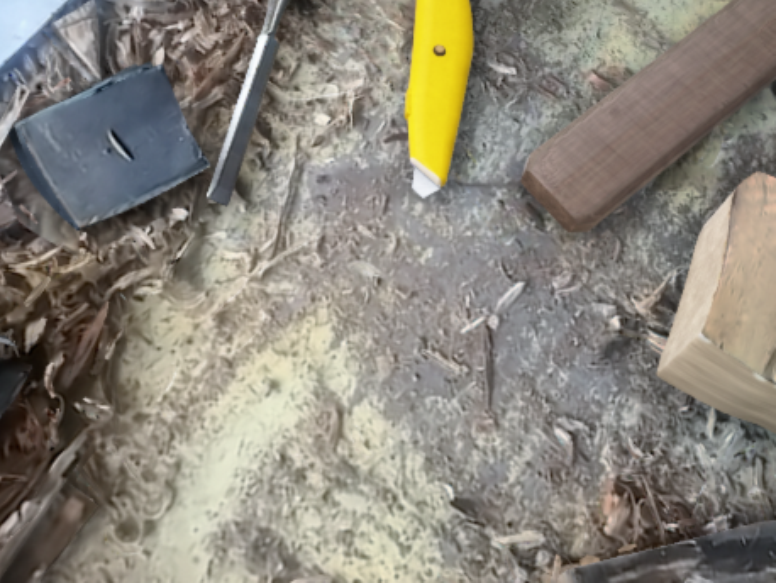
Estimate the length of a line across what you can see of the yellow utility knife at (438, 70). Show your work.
Real size: about 3.1 cm
Endpoints: (410, 68), (468, 73)
Size in pixels = sqrt((468 - 410)^2 + (73 - 68)^2) = 58 px
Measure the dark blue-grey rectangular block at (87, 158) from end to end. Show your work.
Real size: about 7.8 cm
Endpoints: (34, 185), (182, 111)
Size in pixels = sqrt((182 - 34)^2 + (185 - 111)^2) = 165 px
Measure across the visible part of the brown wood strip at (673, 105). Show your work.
Real size: about 4.9 cm
Endpoints: (642, 67), (701, 140)
Size in pixels = sqrt((701 - 642)^2 + (140 - 67)^2) = 94 px
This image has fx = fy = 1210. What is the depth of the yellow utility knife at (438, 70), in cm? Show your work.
Distance from the camera = focal length * real size / size in pixels = 1210 * 3.1 / 58 = 64.7 cm
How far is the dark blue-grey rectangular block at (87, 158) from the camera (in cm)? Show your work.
Distance from the camera = focal length * real size / size in pixels = 1210 * 7.8 / 165 = 57.2 cm
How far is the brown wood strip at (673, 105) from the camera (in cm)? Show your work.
Distance from the camera = focal length * real size / size in pixels = 1210 * 4.9 / 94 = 63.1 cm
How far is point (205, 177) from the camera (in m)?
0.59
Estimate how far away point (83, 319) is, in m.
0.55
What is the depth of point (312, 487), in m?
0.54
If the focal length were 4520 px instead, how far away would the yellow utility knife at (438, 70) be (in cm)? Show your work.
Distance from the camera = focal length * real size / size in pixels = 4520 * 3.1 / 58 = 241.6 cm
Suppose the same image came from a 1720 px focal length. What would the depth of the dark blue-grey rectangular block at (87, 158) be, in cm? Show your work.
Distance from the camera = focal length * real size / size in pixels = 1720 * 7.8 / 165 = 81.3 cm
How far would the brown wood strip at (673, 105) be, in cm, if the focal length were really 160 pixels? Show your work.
Distance from the camera = focal length * real size / size in pixels = 160 * 4.9 / 94 = 8.3 cm
